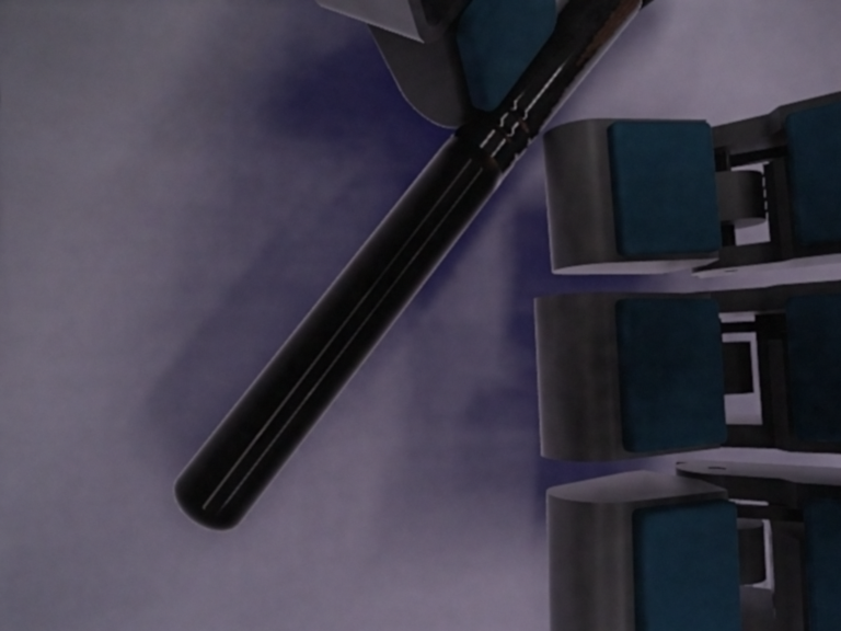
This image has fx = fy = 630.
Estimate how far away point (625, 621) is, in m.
0.087
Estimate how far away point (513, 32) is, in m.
0.095
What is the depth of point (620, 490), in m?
0.097
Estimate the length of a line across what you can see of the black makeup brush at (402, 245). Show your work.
True span: about 1.1 cm
Opposite edges: (378, 226), (434, 270)
Span in the image = sqrt((434 - 378)^2 + (270 - 226)^2) = 71 px
